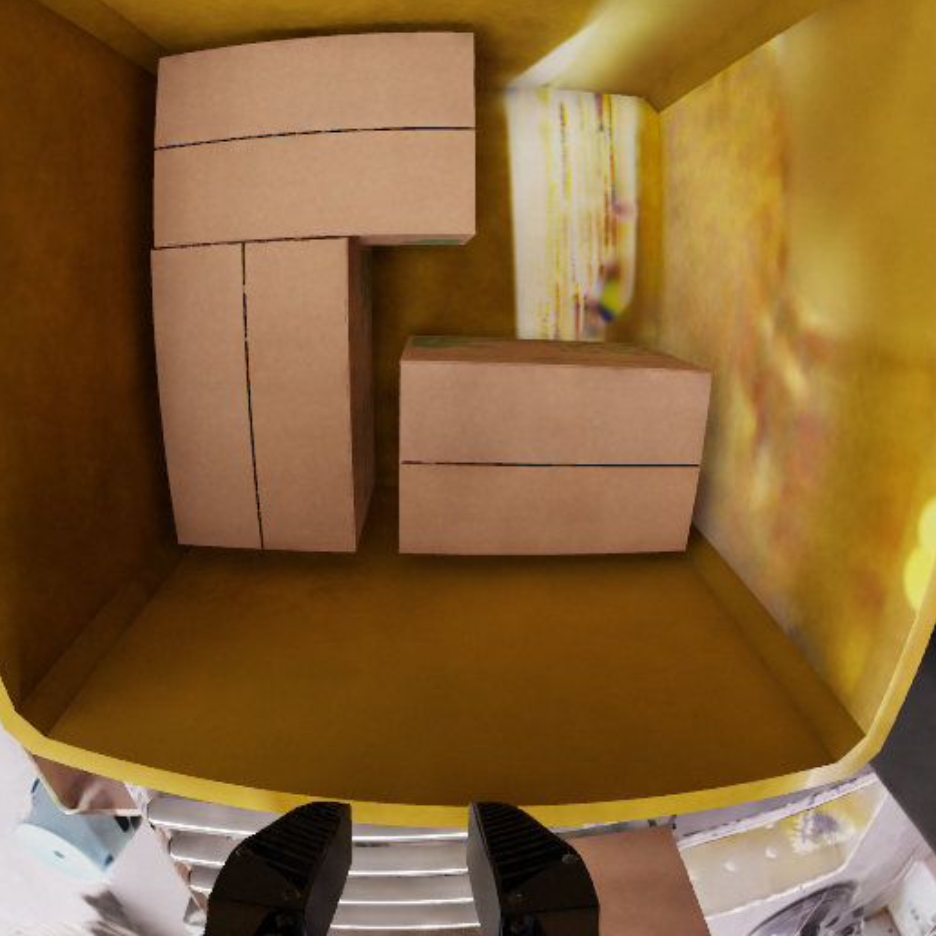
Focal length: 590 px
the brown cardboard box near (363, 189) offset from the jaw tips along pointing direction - 0.096 metres
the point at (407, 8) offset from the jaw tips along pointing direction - 0.055 metres
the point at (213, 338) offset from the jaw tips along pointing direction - 0.125 metres
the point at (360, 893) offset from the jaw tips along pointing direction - 0.269 metres
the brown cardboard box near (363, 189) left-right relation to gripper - Left
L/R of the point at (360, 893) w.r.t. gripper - Left
